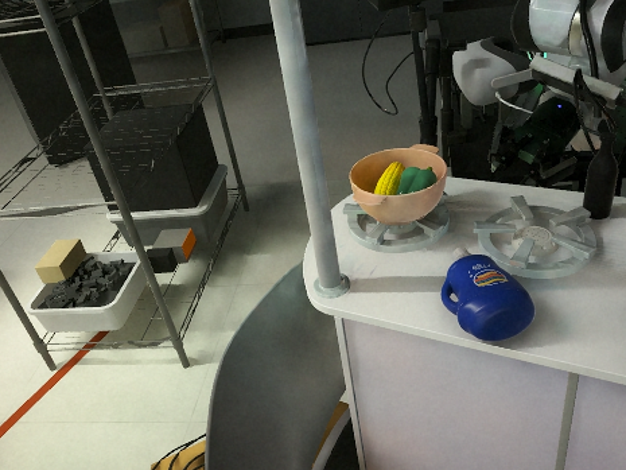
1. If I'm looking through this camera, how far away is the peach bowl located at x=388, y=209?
680 millimeters
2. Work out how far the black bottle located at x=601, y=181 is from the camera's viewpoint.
674 millimeters
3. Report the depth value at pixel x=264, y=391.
771 millimeters
